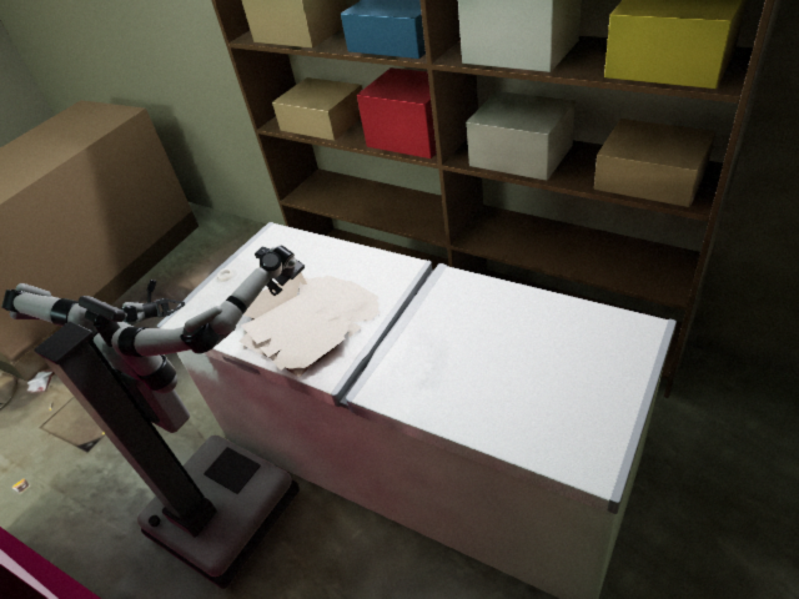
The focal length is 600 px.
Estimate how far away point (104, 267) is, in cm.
369.5
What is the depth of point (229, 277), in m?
2.428
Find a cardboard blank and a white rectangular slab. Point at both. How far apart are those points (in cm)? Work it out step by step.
Cardboard blank: at (340, 298), depth ≈ 225.6 cm
White rectangular slab: at (557, 355), depth ≈ 192.1 cm
Gap in the image plane ≈ 74.5 cm
Depth gap = 225.6 - 192.1 = 33.5 cm
Total distance = √(gap in the image plane² + depth gap²) = √(74.5² + 33.5²) = 81.7 cm
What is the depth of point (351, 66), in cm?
292.0
